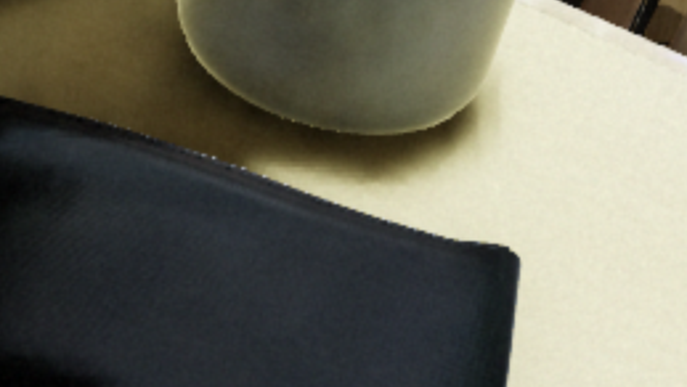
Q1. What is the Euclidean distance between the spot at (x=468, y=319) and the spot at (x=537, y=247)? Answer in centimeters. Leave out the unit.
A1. 5.4

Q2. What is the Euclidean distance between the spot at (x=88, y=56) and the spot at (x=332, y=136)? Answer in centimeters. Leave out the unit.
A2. 5.8

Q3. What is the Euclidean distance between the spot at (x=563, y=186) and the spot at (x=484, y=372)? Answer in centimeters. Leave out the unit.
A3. 8.8

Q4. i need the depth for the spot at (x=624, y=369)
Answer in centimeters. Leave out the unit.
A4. 19.1

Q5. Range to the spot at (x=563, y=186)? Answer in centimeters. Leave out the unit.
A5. 23.3

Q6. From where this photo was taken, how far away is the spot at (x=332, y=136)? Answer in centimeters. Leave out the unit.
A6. 22.9

